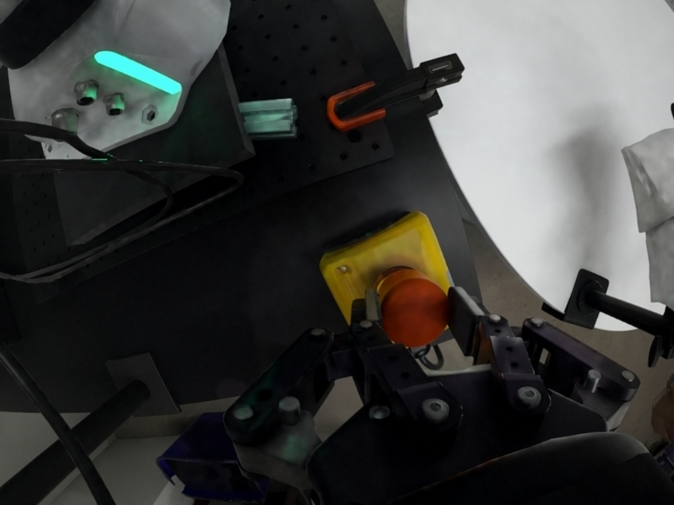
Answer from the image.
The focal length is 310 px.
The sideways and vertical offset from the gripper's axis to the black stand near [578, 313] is 12.8 inches right and 4.9 inches down.
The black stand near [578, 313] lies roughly 15.8 inches from the fingertips.
